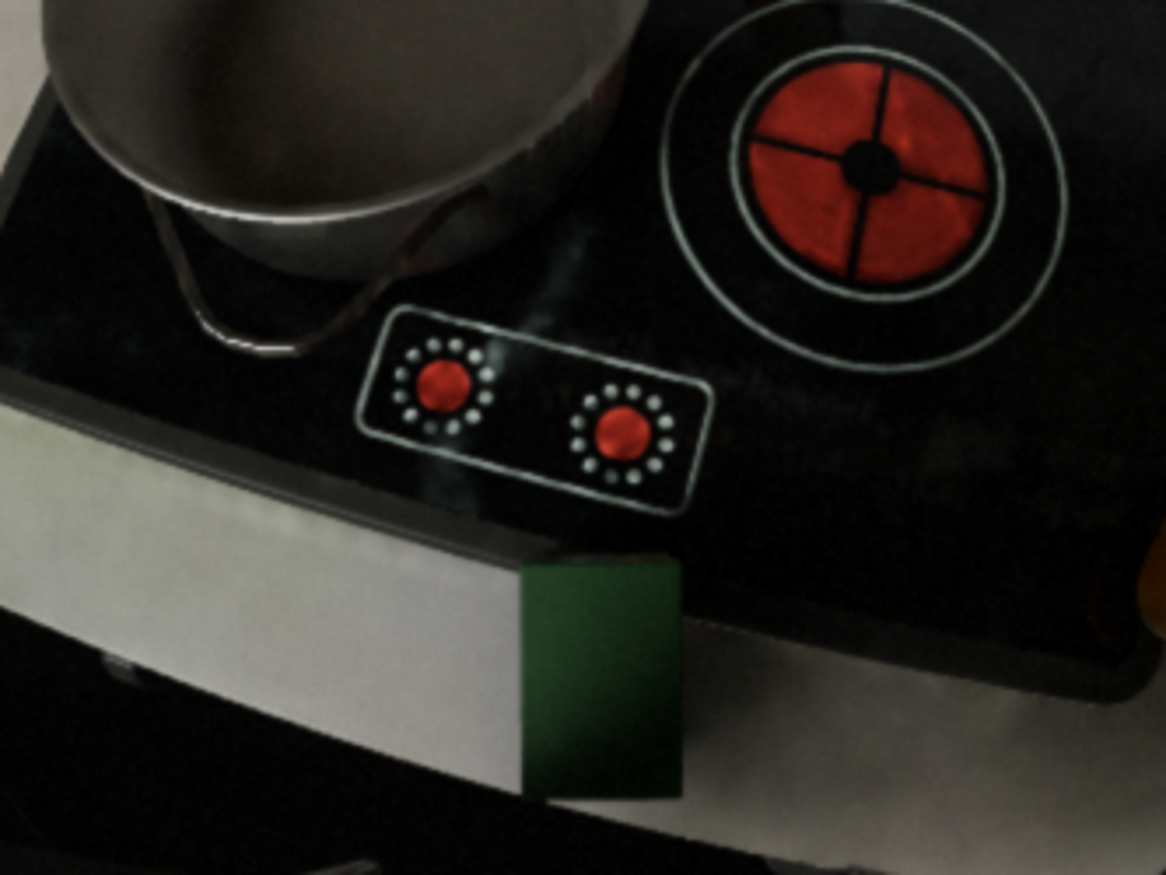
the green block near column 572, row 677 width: 2.5 cm.
